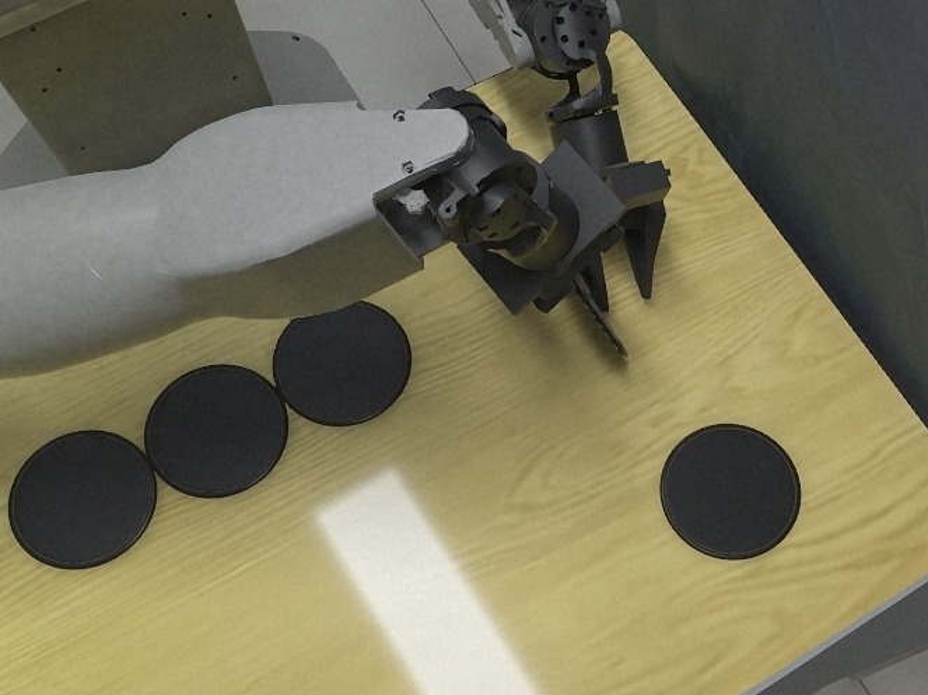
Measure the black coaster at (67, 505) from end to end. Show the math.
Real span ~ 11.3 cm
Edges: (14, 534), (150, 466)
Apparent span = sqrt((150 - 14)**2 + (534 - 466)**2) = 152 px
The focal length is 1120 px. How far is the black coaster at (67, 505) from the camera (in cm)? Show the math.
Distance = focal length * real span / apparent span = 1120 * 11.3 / 152 = 83.3 cm
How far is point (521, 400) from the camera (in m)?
0.921
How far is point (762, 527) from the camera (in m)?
0.891
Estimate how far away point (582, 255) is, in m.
0.745
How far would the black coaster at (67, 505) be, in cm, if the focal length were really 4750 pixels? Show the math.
Distance = focal length * real span / apparent span = 4750 * 11.3 / 152 = 353.1 cm
